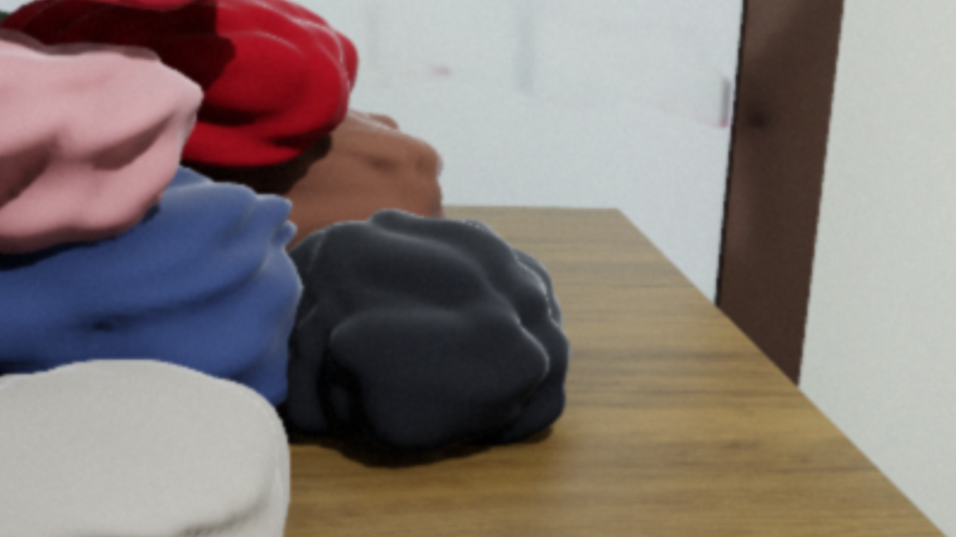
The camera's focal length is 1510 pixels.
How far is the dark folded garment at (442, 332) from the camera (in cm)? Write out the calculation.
Physical span ≈ 13.5 cm
Opposite edges: (292, 328), (567, 337)
Span in pixels = sqrt((567 - 292)^2 + (337 - 328)^2) = 275 px
Depth = focal length * physical span / span in pixels = 1510 * 13.5 / 275 = 74.1 cm
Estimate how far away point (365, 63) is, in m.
1.18
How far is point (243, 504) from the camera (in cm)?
53.0
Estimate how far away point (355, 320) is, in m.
0.73
